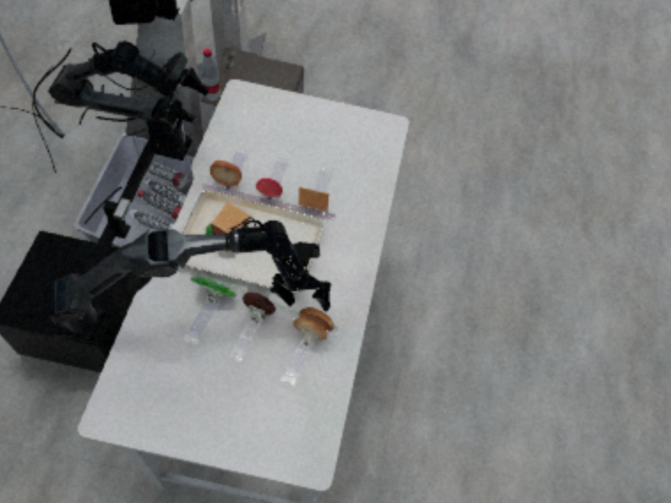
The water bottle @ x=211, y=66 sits 2.40 meters from the camera.
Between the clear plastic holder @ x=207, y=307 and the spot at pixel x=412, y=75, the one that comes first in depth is the clear plastic holder @ x=207, y=307.
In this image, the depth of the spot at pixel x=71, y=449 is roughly 2.28 meters.
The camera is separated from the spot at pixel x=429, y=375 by 2.49 meters.
